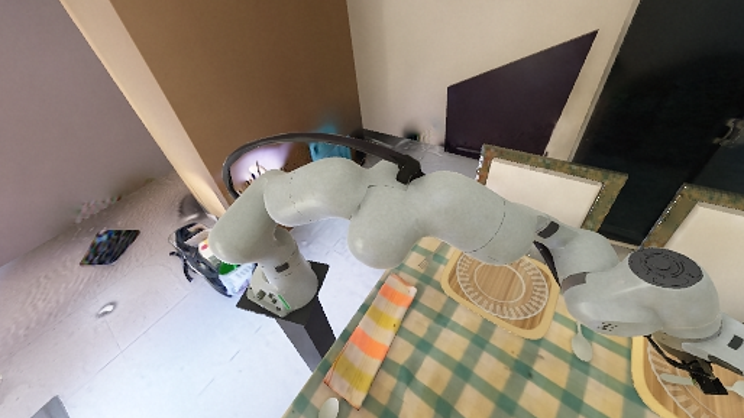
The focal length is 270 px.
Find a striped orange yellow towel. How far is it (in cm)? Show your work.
Location: (368, 355)
Endpoints: (340, 396), (410, 285)
Size in the image = sqrt((410 - 340)^2 + (396 - 285)^2) = 131 px
Physical size: about 32.5 cm
Distance = focal length * physical size / size in the image = 270 * 32.5 / 131 = 67.0 cm
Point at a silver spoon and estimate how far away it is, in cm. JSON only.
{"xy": [329, 410], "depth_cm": 61.8}
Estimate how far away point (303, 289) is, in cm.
78.4
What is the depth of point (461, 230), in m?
0.40
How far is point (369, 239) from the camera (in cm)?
39.8
